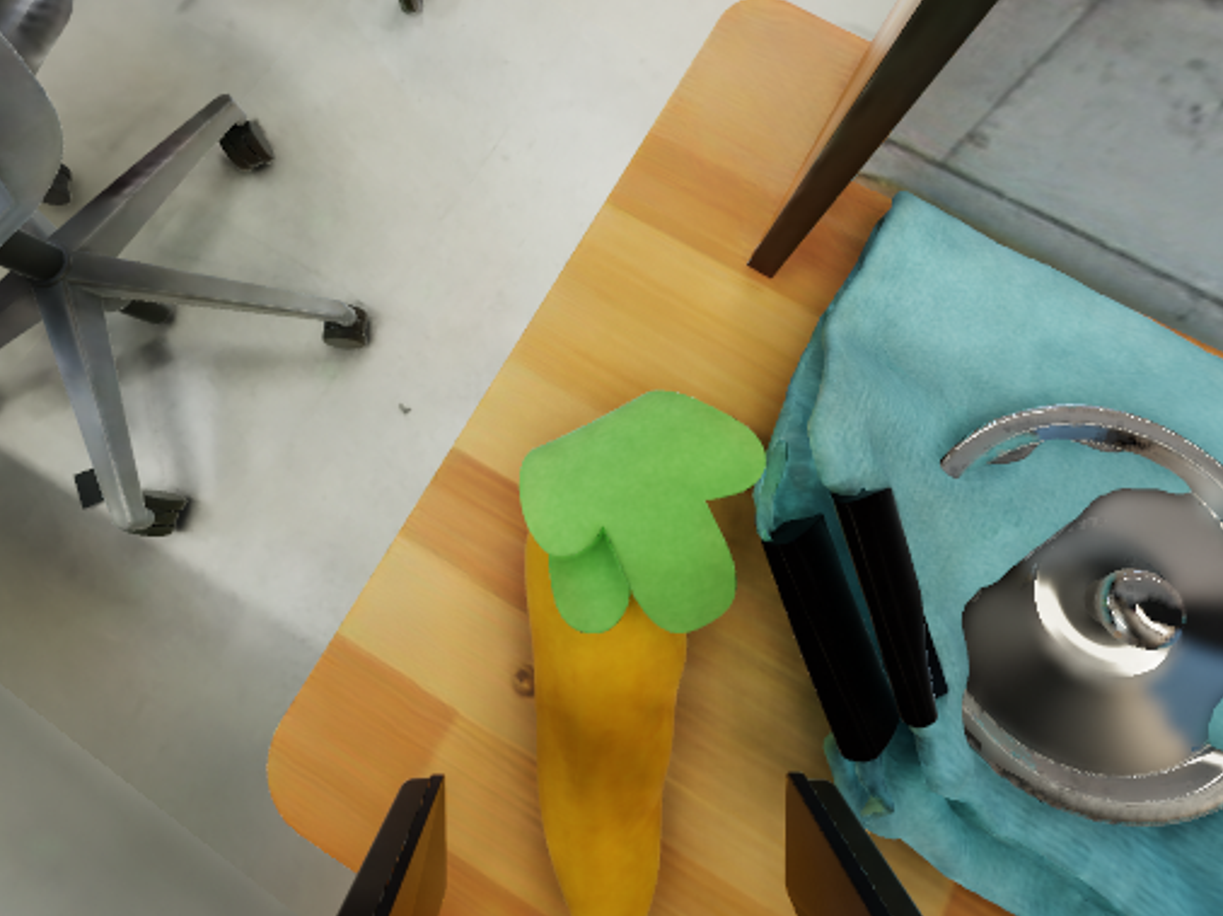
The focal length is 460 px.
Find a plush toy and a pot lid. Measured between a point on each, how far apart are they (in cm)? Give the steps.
Plush toy: at (639, 559), depth: about 9.3 cm
Pot lid: at (1158, 569), depth: about 11.3 cm
Gap in the image plane: about 13.1 cm
Depth gap = 11.3 - 9.3 = 2.0 cm
Straight-line distance = sqrt(gap in the image plane^2 + depth gap^2) = sqrt(13.1^2 + 2.0^2) = 13.3 cm
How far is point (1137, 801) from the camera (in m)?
0.106
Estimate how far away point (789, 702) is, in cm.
12.4
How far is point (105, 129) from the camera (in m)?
0.800
